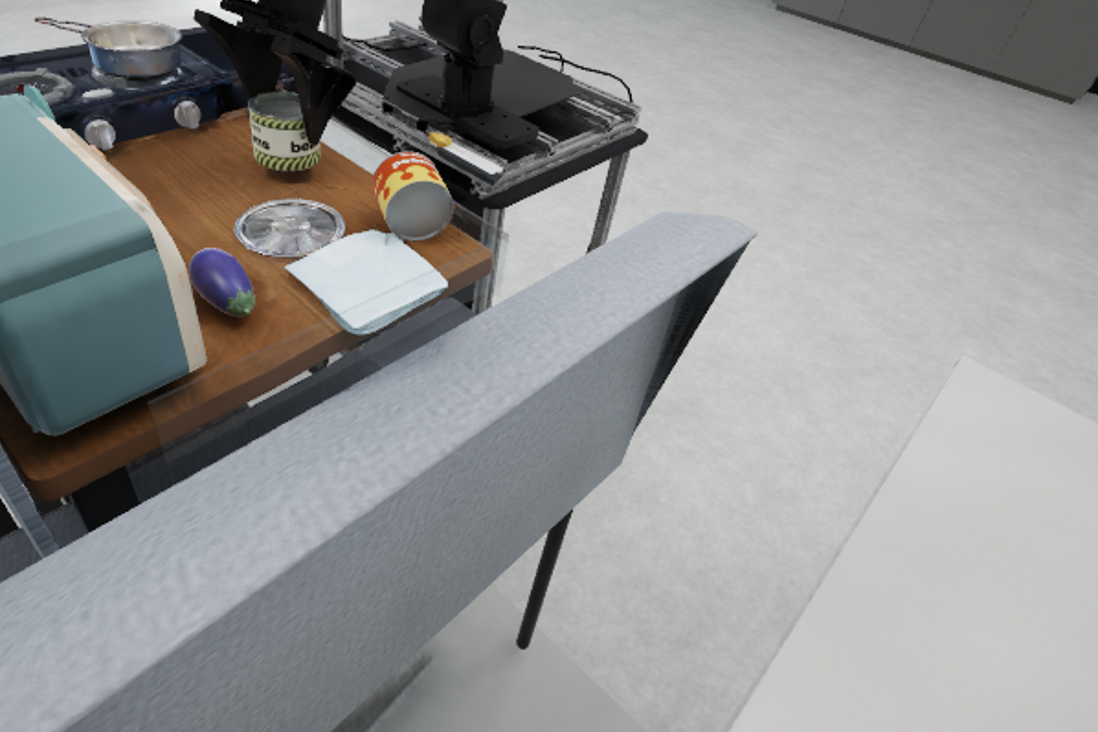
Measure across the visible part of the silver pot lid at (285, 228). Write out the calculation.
Real span ≈ 9.9 cm
Edge pixels: (235, 228), (344, 228)
Span in pixels = 344 − 235 = 109 px
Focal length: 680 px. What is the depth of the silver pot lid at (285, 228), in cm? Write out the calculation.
Depth = focal length × real span / span in pixels = 680 × 9.9 / 109 = 61.8 cm
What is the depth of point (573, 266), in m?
0.53
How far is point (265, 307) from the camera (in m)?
0.55
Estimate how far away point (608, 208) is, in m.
1.09
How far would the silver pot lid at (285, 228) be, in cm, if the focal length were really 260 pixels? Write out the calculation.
Depth = focal length × real span / span in pixels = 260 × 9.9 / 109 = 23.6 cm
